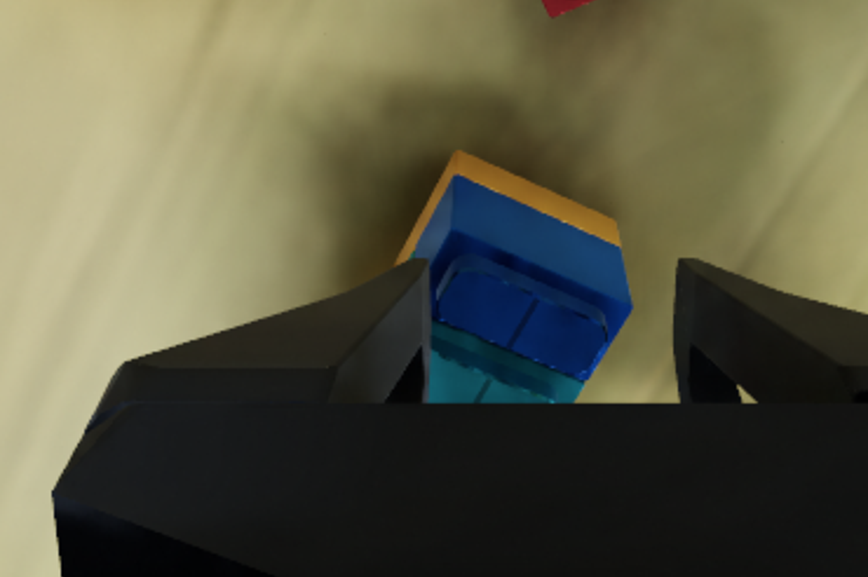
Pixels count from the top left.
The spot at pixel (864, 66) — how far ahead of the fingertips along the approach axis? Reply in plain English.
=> 4 cm in the pointing direction.
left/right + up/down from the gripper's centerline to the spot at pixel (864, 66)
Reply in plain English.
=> You'd go 5 cm right and 2 cm up.
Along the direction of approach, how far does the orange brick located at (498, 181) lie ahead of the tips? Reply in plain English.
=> The orange brick located at (498, 181): 3 cm.
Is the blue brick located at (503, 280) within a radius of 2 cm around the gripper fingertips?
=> Yep
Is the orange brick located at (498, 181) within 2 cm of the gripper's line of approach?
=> Yep
